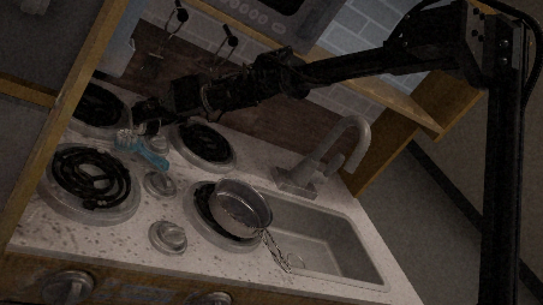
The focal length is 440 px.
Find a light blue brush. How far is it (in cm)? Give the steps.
Position in the image: (126, 141)
Edges: (116, 136), (169, 162)
Span in pixels = √((169 − 116)² + (162 − 136)²) = 59 px
True span ≈ 9.1 cm
Distance = focal length × true span ÷ span in pixels = 440 × 9.1 ÷ 59 = 67.9 cm
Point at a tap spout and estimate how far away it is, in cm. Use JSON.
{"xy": [336, 132], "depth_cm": 79.7}
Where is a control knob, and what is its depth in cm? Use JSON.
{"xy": [55, 294], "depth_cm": 48.2}
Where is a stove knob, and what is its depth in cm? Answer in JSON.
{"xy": [161, 143], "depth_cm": 69.4}
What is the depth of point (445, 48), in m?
0.332
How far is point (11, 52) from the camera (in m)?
0.324
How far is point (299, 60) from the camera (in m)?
0.500
